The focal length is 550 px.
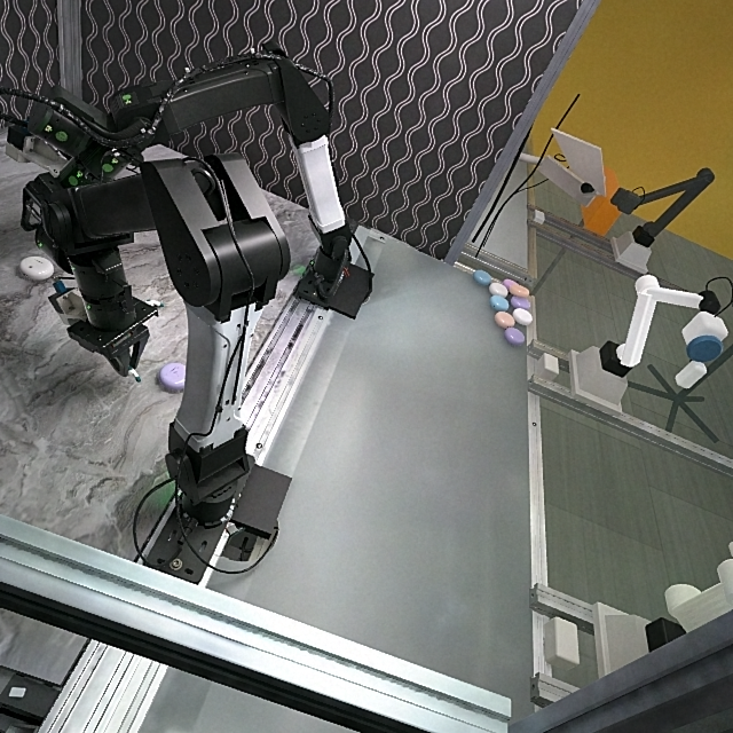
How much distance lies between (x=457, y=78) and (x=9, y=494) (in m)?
1.091

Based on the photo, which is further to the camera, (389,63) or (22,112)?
(22,112)

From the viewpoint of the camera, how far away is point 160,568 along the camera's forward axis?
0.644m

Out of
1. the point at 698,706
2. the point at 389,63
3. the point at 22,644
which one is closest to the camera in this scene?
the point at 698,706

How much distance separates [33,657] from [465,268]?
1213 millimetres

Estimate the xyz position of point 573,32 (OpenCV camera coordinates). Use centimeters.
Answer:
(39.6, -63.9, 104.5)

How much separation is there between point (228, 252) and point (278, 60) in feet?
1.577

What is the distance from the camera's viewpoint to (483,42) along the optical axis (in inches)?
42.86

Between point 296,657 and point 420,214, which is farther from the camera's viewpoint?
point 420,214

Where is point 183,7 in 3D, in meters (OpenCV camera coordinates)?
(-0.395, -0.777, 1.180)

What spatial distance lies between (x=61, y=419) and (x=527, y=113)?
1.052 metres

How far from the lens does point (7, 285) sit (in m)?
0.883

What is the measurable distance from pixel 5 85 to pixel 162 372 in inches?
32.72

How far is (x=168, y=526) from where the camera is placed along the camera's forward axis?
683mm

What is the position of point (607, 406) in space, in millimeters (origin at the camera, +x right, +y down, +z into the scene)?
(506, 83, 1145)

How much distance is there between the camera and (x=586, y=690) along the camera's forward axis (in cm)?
24.6

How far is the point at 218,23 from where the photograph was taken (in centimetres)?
118.2

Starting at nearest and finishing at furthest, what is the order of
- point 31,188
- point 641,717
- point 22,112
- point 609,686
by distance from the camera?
point 641,717, point 609,686, point 31,188, point 22,112

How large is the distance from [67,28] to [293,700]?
4.863 ft

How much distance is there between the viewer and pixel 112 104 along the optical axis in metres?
0.775

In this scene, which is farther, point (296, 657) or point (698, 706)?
point (296, 657)

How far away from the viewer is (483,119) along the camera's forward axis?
1182mm

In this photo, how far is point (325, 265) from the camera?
1.128 m
